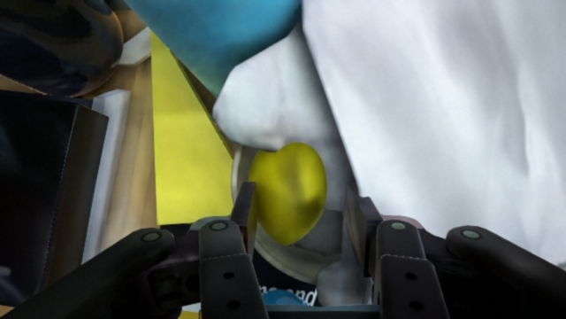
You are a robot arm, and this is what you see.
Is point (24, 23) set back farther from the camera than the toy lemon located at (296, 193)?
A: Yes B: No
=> A: Yes
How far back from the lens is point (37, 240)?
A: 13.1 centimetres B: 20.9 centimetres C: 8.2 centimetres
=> B: 20.9 centimetres
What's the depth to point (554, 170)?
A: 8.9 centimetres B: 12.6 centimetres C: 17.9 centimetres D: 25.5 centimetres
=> C: 17.9 centimetres
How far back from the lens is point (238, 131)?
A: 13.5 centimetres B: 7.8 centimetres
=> A: 13.5 centimetres
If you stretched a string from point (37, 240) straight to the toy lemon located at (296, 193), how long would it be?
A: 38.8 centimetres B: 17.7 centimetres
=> B: 17.7 centimetres
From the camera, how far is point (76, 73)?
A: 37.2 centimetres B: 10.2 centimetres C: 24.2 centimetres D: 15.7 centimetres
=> C: 24.2 centimetres
